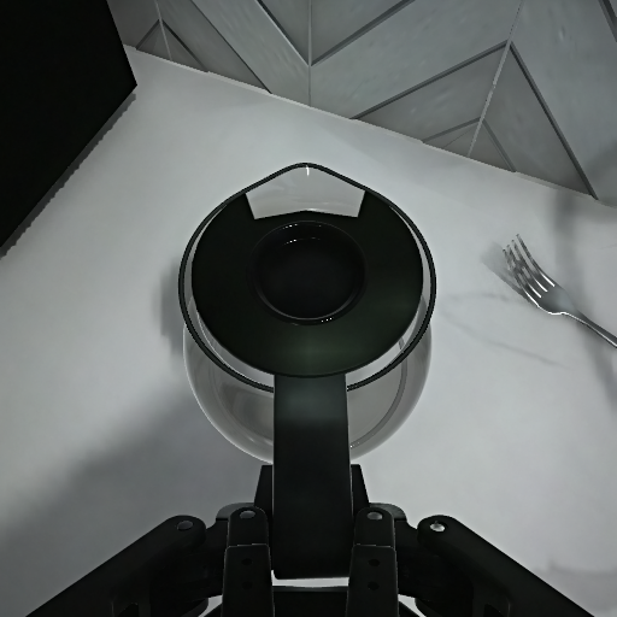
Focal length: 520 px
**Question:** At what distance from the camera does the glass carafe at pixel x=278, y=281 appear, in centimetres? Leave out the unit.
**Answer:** 20.2

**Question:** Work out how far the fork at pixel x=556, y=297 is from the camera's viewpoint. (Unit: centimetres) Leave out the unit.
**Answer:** 37.6

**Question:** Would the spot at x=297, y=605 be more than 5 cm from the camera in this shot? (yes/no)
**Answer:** yes

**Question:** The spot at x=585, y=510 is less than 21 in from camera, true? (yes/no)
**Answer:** yes

